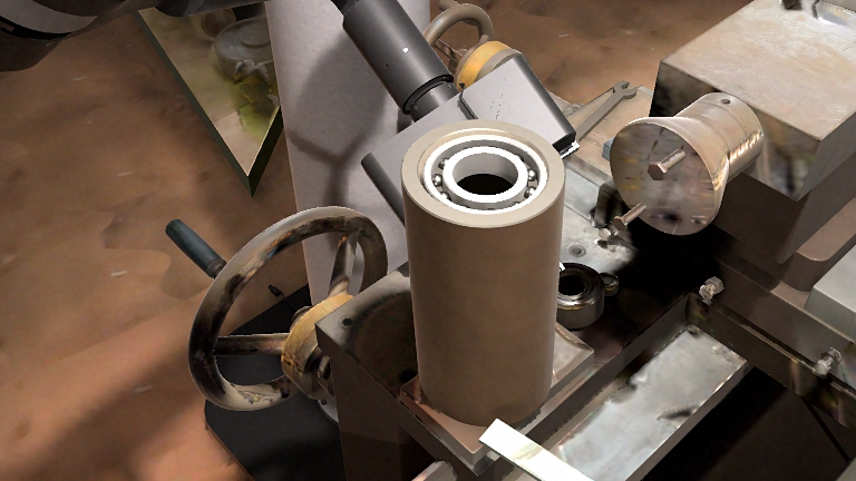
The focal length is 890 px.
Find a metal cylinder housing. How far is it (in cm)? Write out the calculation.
Position in the image: (495, 337)
Edges: (410, 279), (559, 265)
Span in pixels = sqrt((559 - 410)^2 + (279 - 265)^2) = 150 px
Physical span ≈ 8.8 cm
Depth = focal length * physical span / span in pixels = 890 * 8.8 / 150 = 52.2 cm
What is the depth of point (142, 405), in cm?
147.2
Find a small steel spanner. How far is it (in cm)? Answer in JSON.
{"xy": [619, 90], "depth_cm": 82.4}
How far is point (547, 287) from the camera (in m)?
0.518
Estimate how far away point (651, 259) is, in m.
0.706
